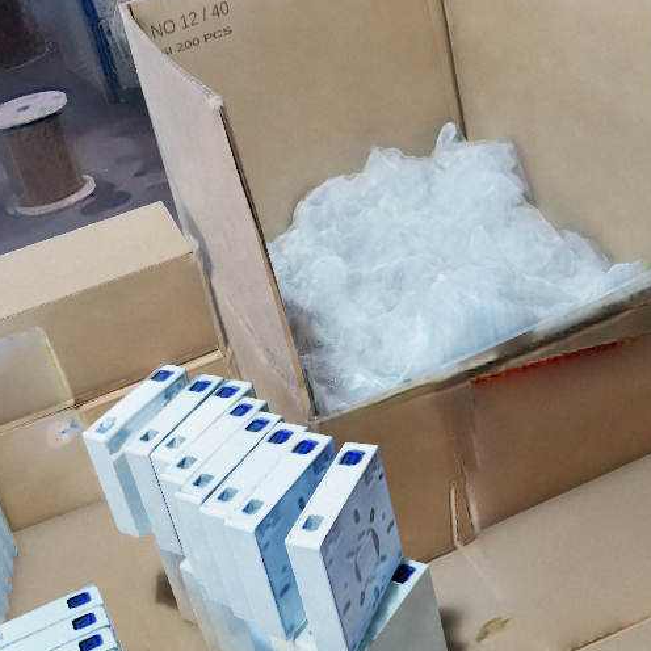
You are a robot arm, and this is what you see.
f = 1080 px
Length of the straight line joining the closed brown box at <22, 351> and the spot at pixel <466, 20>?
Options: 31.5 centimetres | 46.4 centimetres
46.4 centimetres
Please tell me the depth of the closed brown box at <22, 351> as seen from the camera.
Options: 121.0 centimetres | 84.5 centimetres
84.5 centimetres
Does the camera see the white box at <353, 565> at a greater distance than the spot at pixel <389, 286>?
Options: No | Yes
No
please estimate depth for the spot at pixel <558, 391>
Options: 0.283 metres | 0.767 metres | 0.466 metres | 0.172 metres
0.767 metres
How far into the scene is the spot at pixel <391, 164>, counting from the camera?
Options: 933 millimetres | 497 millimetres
933 millimetres
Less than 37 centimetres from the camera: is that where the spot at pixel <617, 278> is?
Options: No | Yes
No
